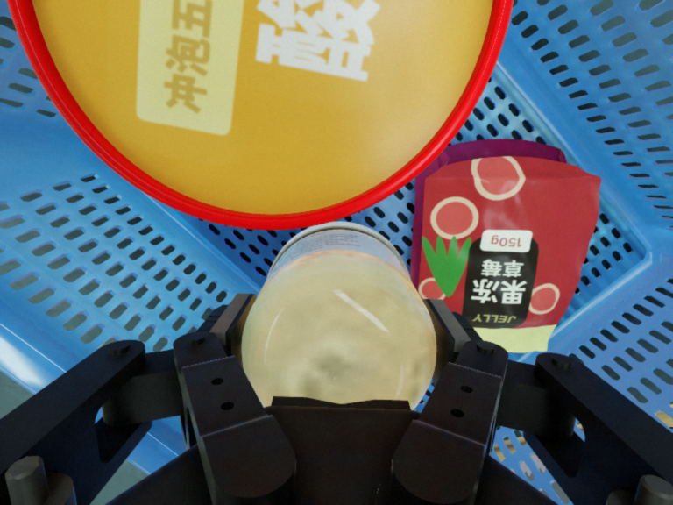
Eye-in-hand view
(1) Estimate the distance that separates point (664,187) and point (264,385). Measure in centimetres. Tell me briefly.
Solution: Roughly 21.1 cm.
(2) Could you estimate how far point (383,342) is from the camera? Measure in centimetres. Tell me briefly.
Solution: Close to 11.4 cm.
(3) Q: distance between point (581,312) and point (383,342)? Measure in centimetres. Tell me briefly.
Solution: About 18.2 cm, straight-line.
(4) How far away from the viewer does point (581,312) sit? Measure in centimetres. Answer in a sentence.
Solution: The camera is 23.3 cm from point (581,312).
